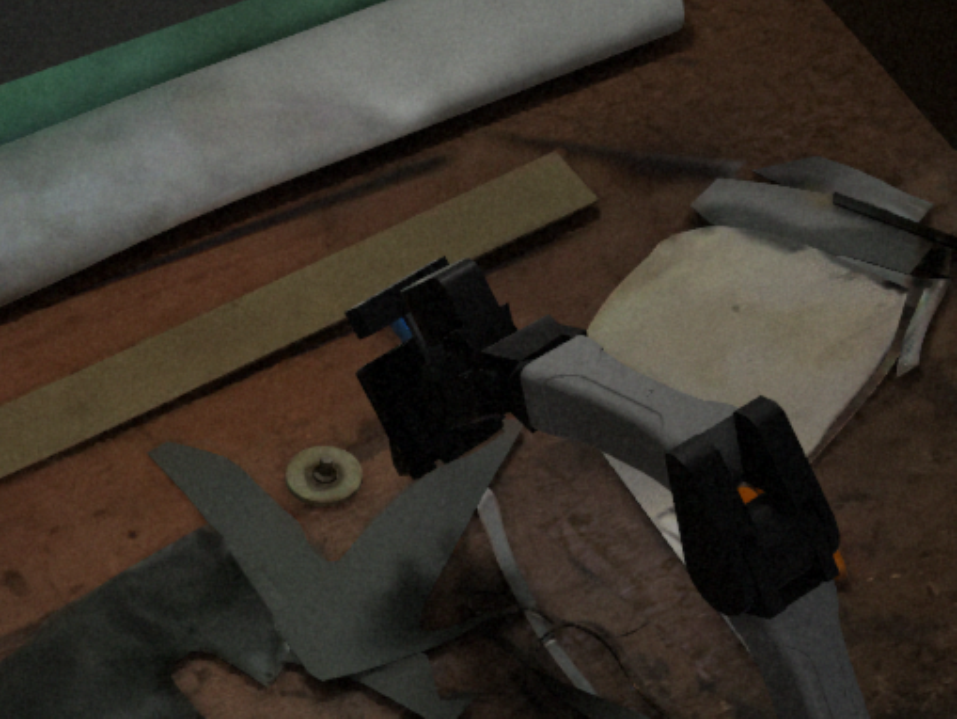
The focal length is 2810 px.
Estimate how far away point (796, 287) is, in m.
2.568
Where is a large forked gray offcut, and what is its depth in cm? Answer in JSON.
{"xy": [386, 584], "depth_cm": 235.4}
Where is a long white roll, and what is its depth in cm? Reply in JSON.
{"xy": [31, 185], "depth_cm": 260.1}
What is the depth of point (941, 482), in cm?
243.6
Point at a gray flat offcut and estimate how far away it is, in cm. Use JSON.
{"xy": [788, 174], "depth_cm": 270.0}
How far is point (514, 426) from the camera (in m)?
2.466
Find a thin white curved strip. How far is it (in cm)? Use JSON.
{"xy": [495, 516], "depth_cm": 240.6}
